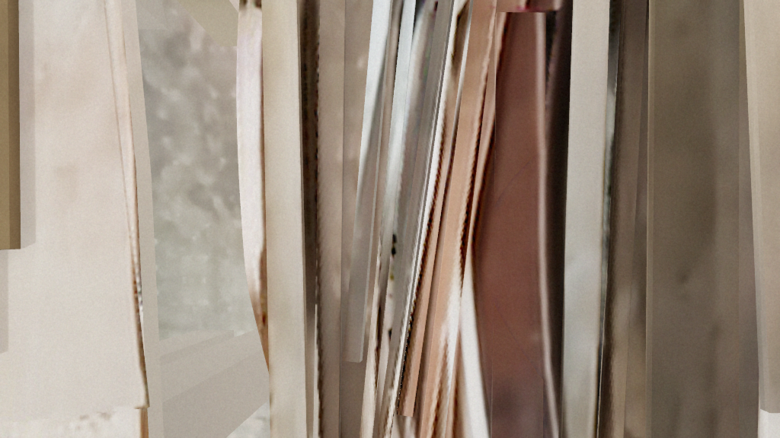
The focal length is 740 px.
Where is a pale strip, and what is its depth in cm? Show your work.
Pixel: (288, 182)
Opposite edges: (265, 219), (303, 218)
Apparent size = √((303 - 265)² + (219 - 218)²) = 38 px
Actual size ≈ 2.1 cm
Distance = focal length · actual size / apparent size = 740 · 2.1 / 38 = 40.9 cm
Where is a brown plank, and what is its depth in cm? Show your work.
Pixel: (704, 106)
Opposite edges: (646, 218), (738, 219)
Apparent size = √((738 - 646)² + (219 - 218)²) = 92 px
Actual size ≈ 4.4 cm
Distance = focal length · actual size / apparent size = 740 · 4.4 / 92 = 35.4 cm
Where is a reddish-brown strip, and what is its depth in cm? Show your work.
Pixel: (527, 58)
Opposite edges: (520, 12), (520, 170)
Apparent size = 170 - 12 = 158 px
Actual size ≈ 9.2 cm
Distance = focal length · actual size / apparent size = 740 · 9.2 / 158 = 43.1 cm
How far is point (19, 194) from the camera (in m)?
0.348
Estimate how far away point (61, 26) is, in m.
0.354
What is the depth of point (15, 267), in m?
0.347
